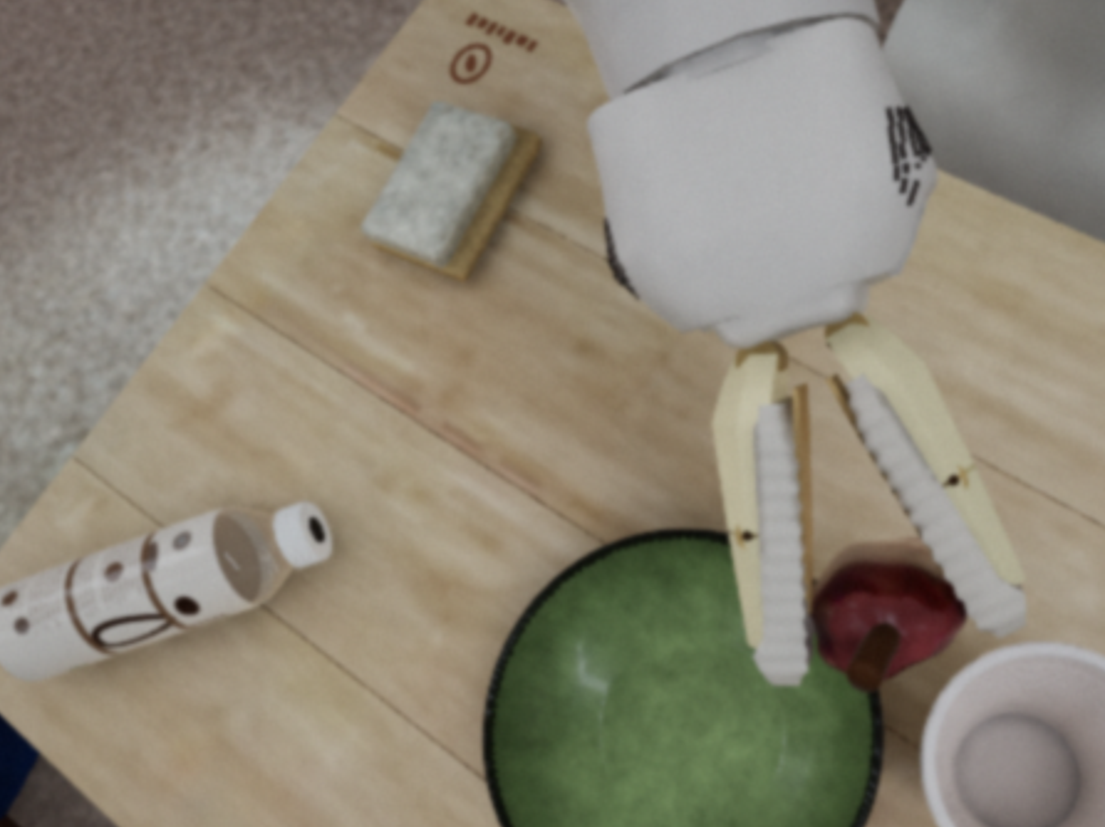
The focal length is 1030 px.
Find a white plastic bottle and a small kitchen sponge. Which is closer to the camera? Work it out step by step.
White plastic bottle: at (226, 583), depth ≈ 59.2 cm
Small kitchen sponge: at (432, 224), depth ≈ 66.3 cm
Depths: 59.2 < 66.3
Closer to the camera: white plastic bottle
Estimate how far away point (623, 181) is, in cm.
28.1
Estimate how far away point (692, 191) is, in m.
0.271
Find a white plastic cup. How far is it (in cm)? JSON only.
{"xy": [1081, 801], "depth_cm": 50.6}
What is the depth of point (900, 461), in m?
0.280
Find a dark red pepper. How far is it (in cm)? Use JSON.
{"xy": [858, 622], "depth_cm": 29.3}
